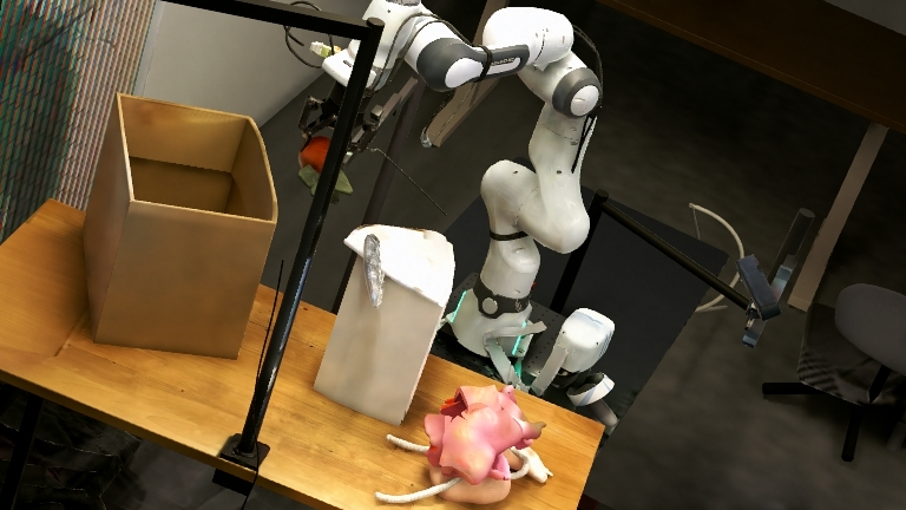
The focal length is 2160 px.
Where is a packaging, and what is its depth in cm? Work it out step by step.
Pixel: (371, 365)
Edges: (366, 415), (405, 227)
Apparent span = √((405 - 366)² + (415 - 227)²) = 192 px
Real span ≈ 36.2 cm
Depth = focal length × real span / apparent span = 2160 × 36.2 / 192 = 407.2 cm
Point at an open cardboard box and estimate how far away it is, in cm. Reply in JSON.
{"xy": [165, 270], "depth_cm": 391.0}
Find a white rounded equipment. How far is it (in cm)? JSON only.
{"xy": [575, 335], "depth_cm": 434.7}
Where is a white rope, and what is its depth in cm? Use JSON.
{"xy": [401, 499], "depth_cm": 382.9}
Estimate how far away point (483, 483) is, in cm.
388.3
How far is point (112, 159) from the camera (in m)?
4.052
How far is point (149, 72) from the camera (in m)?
5.481
